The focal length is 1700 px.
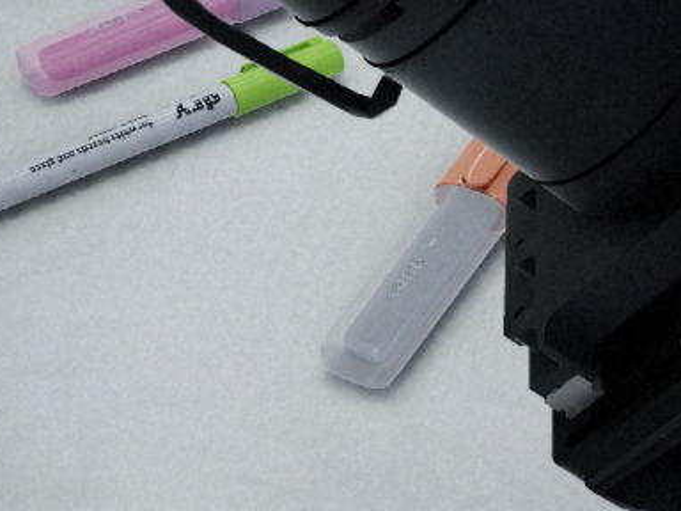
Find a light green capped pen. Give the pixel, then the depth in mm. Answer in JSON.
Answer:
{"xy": [2, 192], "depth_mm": 521}

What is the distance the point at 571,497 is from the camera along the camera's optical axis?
1.439ft

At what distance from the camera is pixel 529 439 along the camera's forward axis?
1.490 ft

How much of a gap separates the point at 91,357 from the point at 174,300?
3.2 centimetres

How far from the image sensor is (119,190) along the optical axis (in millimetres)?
536

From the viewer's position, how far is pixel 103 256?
51.2 centimetres

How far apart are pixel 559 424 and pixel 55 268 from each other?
24.1 centimetres

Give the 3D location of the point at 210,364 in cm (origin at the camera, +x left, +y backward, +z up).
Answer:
(3.7, -47.7, -3.1)

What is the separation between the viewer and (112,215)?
52.6 cm

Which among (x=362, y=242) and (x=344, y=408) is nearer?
(x=344, y=408)

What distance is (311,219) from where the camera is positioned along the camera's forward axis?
20.65 inches

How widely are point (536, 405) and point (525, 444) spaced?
15 mm

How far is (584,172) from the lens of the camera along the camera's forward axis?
28.3 cm

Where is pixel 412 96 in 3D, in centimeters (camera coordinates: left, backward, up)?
(-2.4, -57.3, 5.4)

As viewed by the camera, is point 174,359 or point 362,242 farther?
point 362,242

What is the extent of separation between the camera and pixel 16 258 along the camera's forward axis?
51.1cm

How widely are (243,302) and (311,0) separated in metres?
0.235

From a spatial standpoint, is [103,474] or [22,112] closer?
[103,474]
